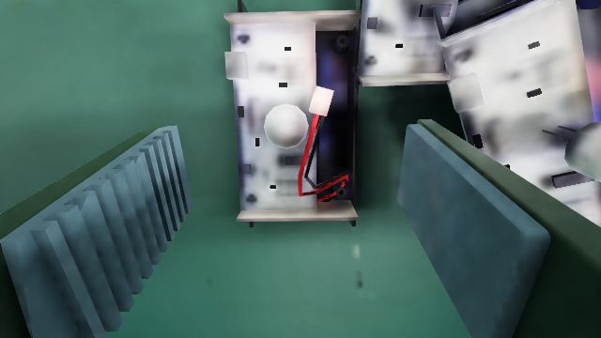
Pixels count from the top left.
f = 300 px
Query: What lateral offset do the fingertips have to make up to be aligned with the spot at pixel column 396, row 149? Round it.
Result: Right 5 cm.
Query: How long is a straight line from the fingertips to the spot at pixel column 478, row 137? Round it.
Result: 6 cm.
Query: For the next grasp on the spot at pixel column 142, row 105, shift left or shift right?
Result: Left.
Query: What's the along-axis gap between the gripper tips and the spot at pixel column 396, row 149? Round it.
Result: 5 cm.
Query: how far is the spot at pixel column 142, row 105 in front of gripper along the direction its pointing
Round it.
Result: 6 cm.
